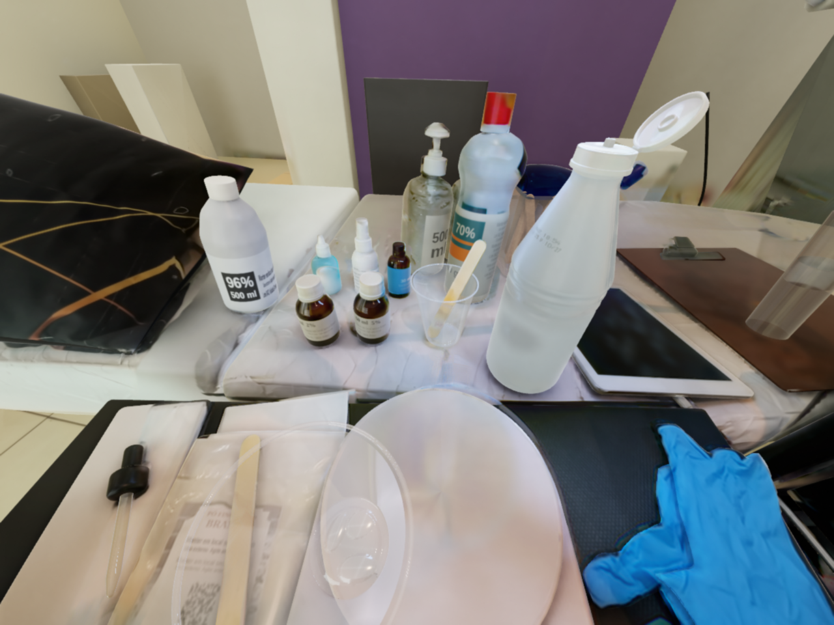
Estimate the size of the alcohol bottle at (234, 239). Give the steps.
Physical size ≈ 14.5 cm
Opposite edges: (220, 201), (261, 311)
Apparent size = √((261 − 220)² + (311 − 201)²) = 117 px
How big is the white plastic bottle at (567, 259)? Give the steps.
Physical size ≈ 19.8 cm
Opposite edges: (499, 381), (614, 177)
Apparent size = √((614 − 499)² + (381 − 177)²) = 234 px
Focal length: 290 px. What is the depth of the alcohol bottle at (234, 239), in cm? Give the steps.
Depth = focal length × physical size / apparent size = 290 × 14.5 / 117 = 35.9 cm
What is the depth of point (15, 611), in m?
0.162
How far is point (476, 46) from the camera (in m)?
1.403
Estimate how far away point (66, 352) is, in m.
0.345
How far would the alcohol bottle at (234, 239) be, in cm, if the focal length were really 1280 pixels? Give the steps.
Depth = focal length × physical size / apparent size = 1280 × 14.5 / 117 = 158.6 cm
